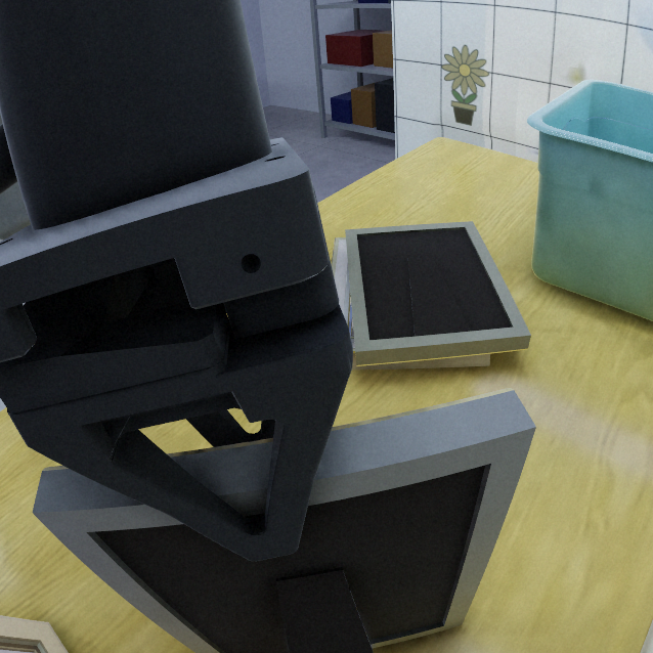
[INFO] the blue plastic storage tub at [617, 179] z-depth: 14.0 in.
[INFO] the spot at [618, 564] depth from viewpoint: 9.9 in.
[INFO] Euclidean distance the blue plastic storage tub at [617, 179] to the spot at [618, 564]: 12.2 in.
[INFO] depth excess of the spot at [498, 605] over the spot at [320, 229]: 7.3 in.
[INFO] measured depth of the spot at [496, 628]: 9.4 in.
